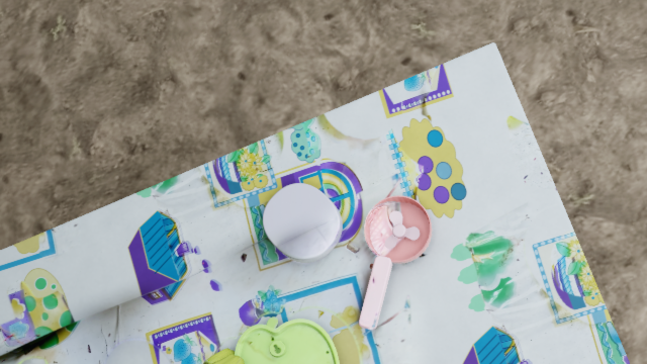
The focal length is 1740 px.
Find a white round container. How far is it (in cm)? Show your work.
Location: (295, 214)
Edge pixels: (274, 195), (330, 251)
Size in pixels = √((330 - 274)² + (251 - 195)²) = 79 px
Physical size ≈ 13.0 cm
Distance = focal length × physical size / size in pixels = 1740 × 13.0 / 79 = 286.3 cm
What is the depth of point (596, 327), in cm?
264.2
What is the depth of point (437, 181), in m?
2.754
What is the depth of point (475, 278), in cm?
270.3
